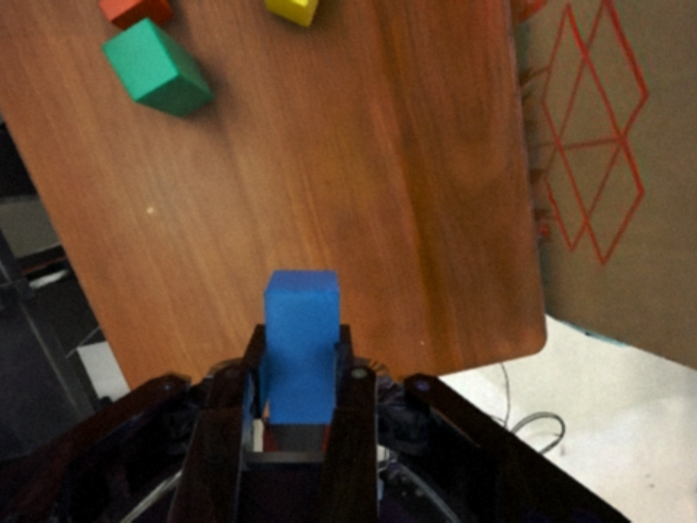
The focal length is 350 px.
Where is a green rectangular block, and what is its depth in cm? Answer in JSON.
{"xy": [160, 82], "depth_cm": 17.5}
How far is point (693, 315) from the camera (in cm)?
18.9
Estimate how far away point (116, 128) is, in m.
0.24
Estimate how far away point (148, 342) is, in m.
0.28
